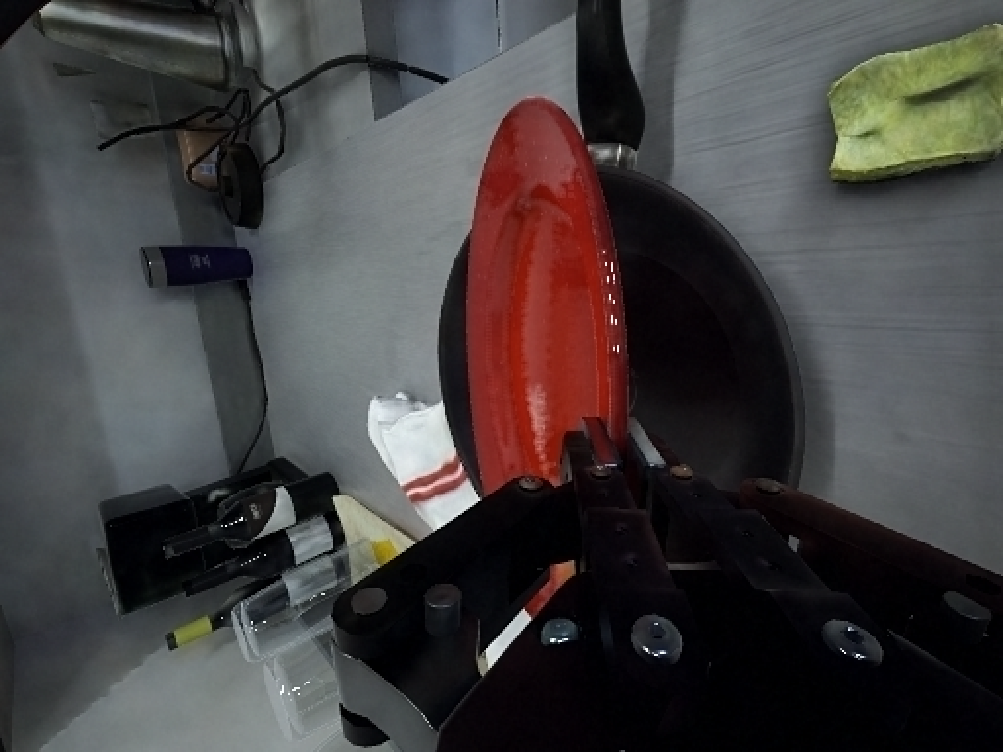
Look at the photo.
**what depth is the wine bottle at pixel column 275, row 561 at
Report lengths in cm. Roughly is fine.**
84 centimeters

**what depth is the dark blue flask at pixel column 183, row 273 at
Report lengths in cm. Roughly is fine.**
94 centimeters

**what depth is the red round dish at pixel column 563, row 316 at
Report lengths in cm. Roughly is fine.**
24 centimeters

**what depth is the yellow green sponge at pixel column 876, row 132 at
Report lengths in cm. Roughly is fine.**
23 centimeters

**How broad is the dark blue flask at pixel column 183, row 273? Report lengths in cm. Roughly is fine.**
8 centimeters

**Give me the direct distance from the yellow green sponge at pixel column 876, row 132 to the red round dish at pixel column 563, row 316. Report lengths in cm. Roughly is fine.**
17 centimeters

